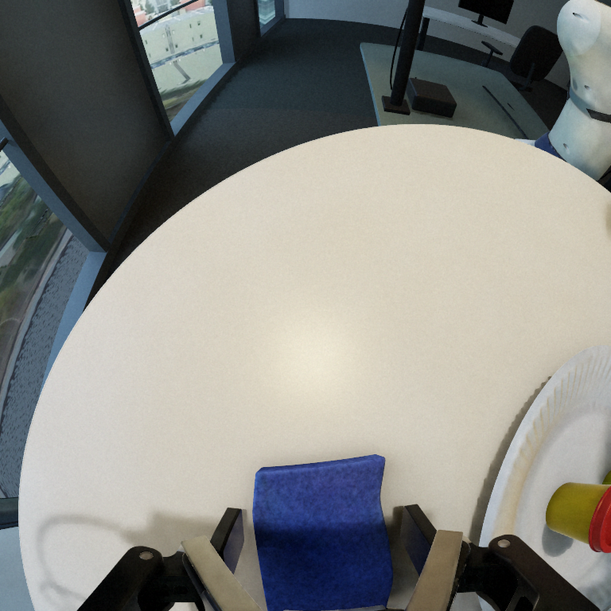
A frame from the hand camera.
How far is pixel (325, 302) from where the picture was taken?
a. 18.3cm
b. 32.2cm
a.
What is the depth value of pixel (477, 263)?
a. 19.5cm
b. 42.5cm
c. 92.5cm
a.
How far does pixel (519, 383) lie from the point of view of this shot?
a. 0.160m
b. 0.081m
a.
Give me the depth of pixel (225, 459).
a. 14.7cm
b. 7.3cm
a.
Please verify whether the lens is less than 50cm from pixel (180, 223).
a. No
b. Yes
b.
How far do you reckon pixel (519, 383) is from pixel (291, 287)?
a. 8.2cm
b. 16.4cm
b.
